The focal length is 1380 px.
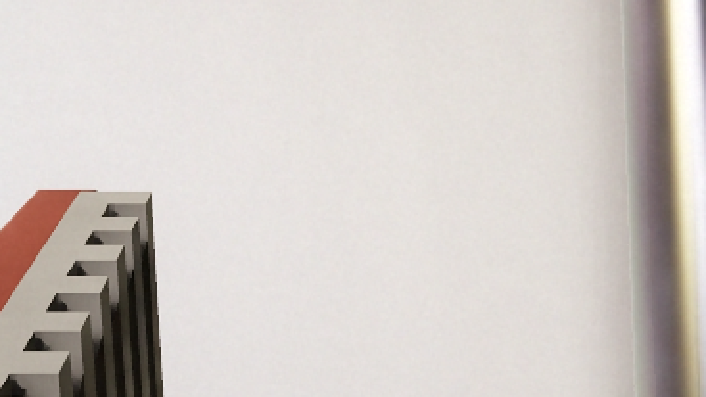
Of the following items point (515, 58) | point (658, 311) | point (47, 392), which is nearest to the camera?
point (47, 392)

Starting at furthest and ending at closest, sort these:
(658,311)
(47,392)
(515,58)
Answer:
(515,58) → (658,311) → (47,392)

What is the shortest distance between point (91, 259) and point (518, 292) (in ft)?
0.30

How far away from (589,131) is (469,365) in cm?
3.0

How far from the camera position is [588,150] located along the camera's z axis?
0.15 metres

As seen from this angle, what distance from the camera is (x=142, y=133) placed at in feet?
0.52

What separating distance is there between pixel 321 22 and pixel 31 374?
10.6 cm

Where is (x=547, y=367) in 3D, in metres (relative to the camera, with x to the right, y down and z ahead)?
(0.021, 0.018, 0.151)

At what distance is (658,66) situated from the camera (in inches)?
5.49

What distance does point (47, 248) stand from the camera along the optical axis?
7.0 centimetres

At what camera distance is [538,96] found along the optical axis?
156 mm

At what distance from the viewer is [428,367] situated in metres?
0.15

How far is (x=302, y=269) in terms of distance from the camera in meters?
0.15

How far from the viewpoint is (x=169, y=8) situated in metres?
0.16

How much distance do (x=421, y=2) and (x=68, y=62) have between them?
41 mm

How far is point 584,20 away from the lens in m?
0.16

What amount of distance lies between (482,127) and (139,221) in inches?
3.33

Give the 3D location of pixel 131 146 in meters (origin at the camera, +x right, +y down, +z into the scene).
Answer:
(-0.025, -0.006, 0.157)

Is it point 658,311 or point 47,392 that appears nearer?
point 47,392

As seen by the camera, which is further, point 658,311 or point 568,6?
point 568,6

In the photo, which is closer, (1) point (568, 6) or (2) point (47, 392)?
(2) point (47, 392)

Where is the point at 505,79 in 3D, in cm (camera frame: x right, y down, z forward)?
(1.7, -1.4, 15.7)
